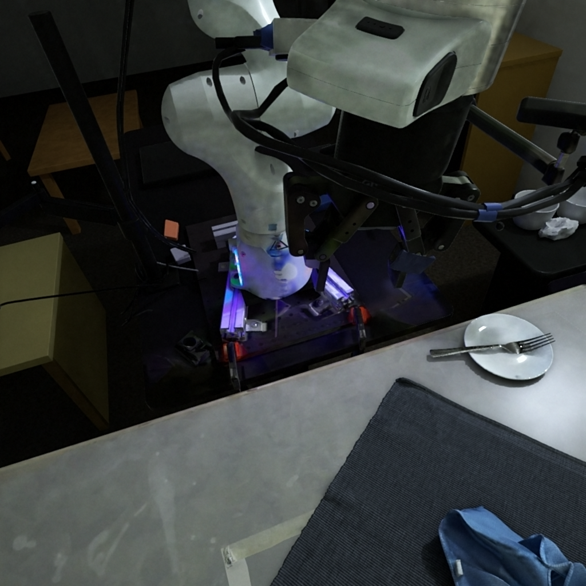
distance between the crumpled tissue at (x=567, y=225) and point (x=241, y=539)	135.3 centimeters
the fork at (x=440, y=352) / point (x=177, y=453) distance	46.0 centimeters
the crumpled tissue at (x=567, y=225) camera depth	134.4 centimeters
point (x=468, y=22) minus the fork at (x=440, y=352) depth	-53.3 centimeters
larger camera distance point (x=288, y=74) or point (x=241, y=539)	point (x=241, y=539)
